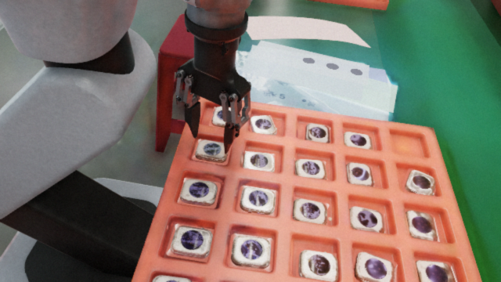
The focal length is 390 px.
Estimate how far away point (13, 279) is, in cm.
88.9
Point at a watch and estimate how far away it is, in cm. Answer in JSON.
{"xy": [360, 218], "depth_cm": 50.5}
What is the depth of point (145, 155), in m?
1.591
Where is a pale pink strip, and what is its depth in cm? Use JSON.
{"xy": [260, 26], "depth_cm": 88.7}
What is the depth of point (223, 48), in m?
0.427
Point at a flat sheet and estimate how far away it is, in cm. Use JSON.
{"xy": [286, 76], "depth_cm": 75.2}
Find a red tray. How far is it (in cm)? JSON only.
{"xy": [388, 161], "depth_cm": 58.2}
